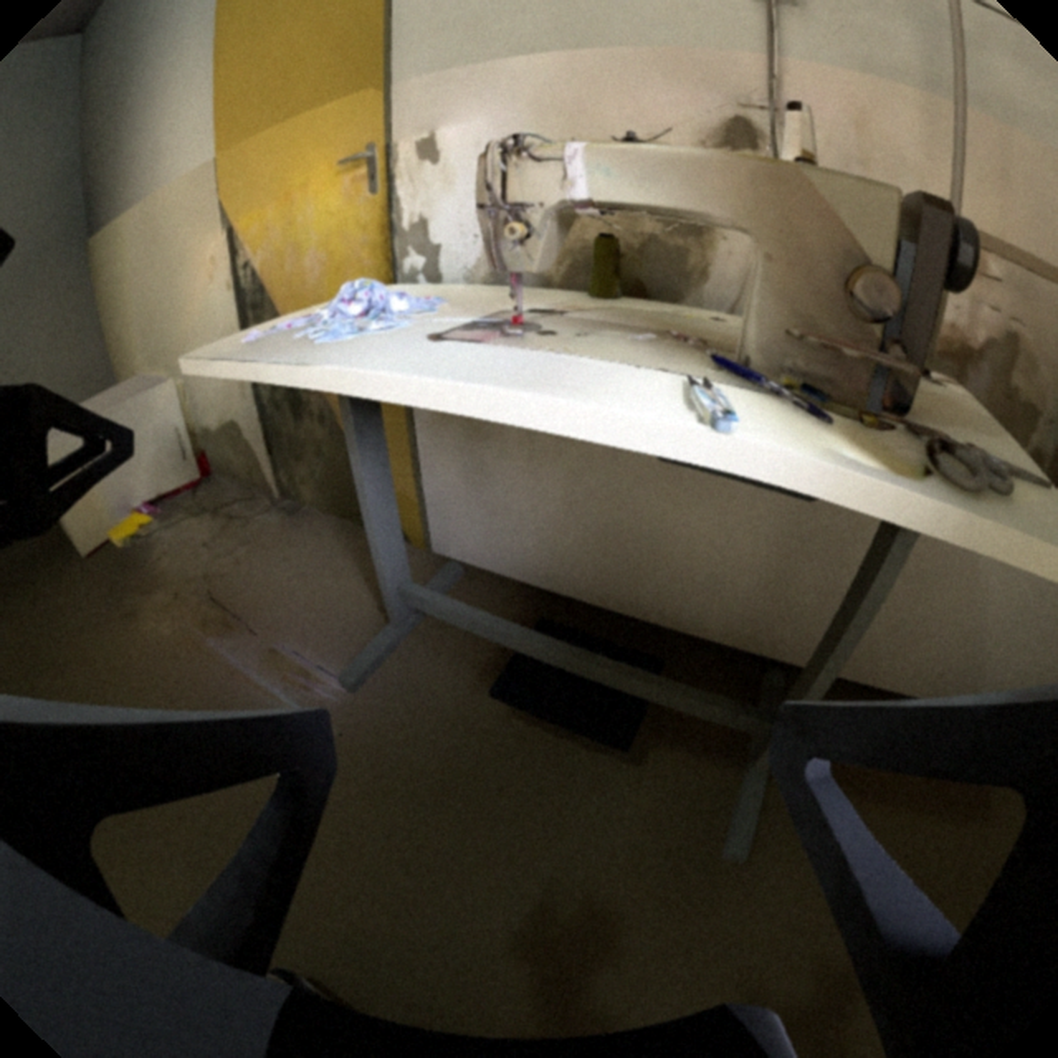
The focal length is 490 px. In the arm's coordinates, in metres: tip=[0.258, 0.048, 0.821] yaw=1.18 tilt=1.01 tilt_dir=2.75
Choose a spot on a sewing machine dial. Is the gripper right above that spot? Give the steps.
Sewing machine dial: at (872, 283)
Spot straight below the gripper: (532, 958)
Offset right in the picture ≈ 0.286 m
Offset up in the picture ≈ 0.322 m
Picture right, in the arm's axes = (cos(yaw), sin(yaw)) = (cos(1.18), sin(1.18)) = (0.381, 0.925)
Picture up, in the arm's axes = (-sin(yaw), cos(yaw)) = (-0.925, 0.381)
Move = offset right × picture right + offset up × picture up = 0.286 × (0.381, 0.925) + 0.322 × (-0.925, 0.381) = (-0.189, 0.387) m
Goal = tip + move = (0.258, 0.048) + (-0.189, 0.387) = (0.069, 0.435) m
Distance to move = √((-0.189)² + 0.387²) = 0.431 m
Lined up (within 0.02 m)? 0.431 ≥ 0.02, so no
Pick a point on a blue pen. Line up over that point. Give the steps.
Blue pen: at (791, 395)
Spot straight below the gripper: (532, 958)
Offset right in the picture ≈ 0.220 m
Offset up in the picture ≈ 0.317 m
Picture right, in the arm's axes = (cos(yaw), sin(yaw)) = (cos(1.18), sin(1.18)) = (0.381, 0.925)
Picture up, in the arm's axes = (-sin(yaw), cos(yaw)) = (-0.925, 0.381)
Move = offset right × picture right + offset up × picture up = 0.220 × (0.381, 0.925) + 0.317 × (-0.925, 0.381) = (-0.209, 0.324) m
Goal = tip + move = (0.258, 0.048) + (-0.209, 0.324) = (0.049, 0.372) m
Distance to move = √((-0.209)² + 0.324²) = 0.386 m
Lined up before the move (within 0.02 m)? 0.386 ≥ 0.02, so no
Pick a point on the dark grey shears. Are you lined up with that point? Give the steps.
Dark grey shears: at (977, 463)
Spot straight below the gripper: (532, 958)
Offset right in the picture ≈ 0.368 m
Offset up in the picture ≈ 0.212 m
Picture right, in the arm's axes = (cos(yaw), sin(yaw)) = (cos(1.18), sin(1.18)) = (0.381, 0.925)
Picture up, in the arm's axes = (-sin(yaw), cos(yaw)) = (-0.925, 0.381)
Move = offset right × picture right + offset up × picture up = 0.368 × (0.381, 0.925) + 0.212 × (-0.925, 0.381) = (-0.056, 0.421) m
Goal = tip + move = (0.258, 0.048) + (-0.056, 0.421) = (0.202, 0.469) m
Distance to move = √((-0.056)² + 0.421²) = 0.425 m
Lined up (within 0.02 m)? 0.425 ≥ 0.02, so no
